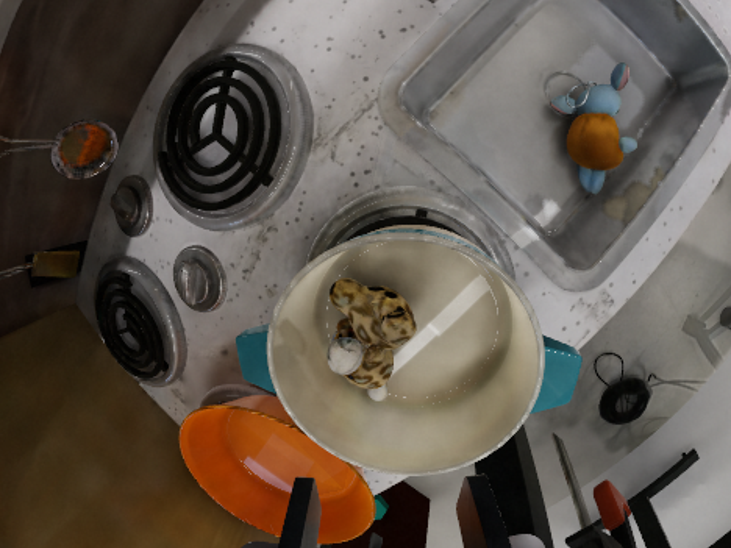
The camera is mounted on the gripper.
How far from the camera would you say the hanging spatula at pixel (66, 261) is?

18.2 cm

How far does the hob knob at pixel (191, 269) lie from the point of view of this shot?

22.1 cm

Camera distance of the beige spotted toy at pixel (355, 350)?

16.6 cm

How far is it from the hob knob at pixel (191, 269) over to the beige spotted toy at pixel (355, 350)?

14.0 cm

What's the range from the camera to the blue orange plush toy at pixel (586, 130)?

18.2 cm

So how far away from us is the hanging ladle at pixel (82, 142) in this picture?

14.3 cm

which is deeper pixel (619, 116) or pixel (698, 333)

pixel (698, 333)

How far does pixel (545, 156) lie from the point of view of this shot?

22.7 cm

